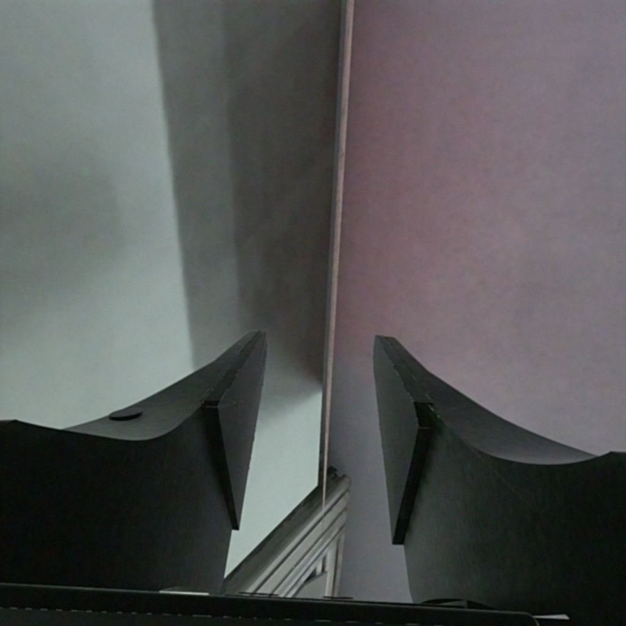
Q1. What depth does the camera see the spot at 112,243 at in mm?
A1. Somewhere near 173 millimetres.

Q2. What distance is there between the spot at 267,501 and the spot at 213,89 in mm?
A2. About 301 millimetres.

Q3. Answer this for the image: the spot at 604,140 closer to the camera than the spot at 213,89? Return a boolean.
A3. False

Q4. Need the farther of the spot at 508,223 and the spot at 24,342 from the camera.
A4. My answer is the spot at 508,223.

